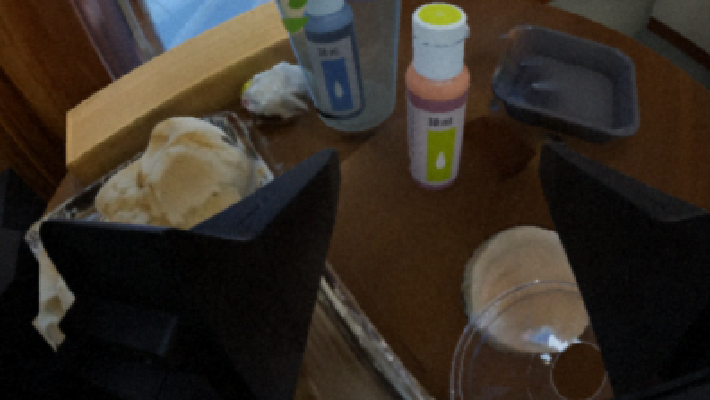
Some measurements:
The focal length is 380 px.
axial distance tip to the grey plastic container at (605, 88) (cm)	16.3
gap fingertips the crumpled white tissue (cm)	17.0
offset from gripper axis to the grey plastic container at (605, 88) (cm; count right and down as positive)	14.8, 2.6
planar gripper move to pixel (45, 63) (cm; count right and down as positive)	-40.0, -1.0
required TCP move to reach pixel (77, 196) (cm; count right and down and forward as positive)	-24.1, 6.7, 6.6
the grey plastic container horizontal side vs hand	right
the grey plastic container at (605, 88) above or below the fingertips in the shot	above
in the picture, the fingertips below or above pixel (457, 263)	above
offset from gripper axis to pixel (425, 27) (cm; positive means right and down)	-0.2, -3.1
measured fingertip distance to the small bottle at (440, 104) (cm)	5.9
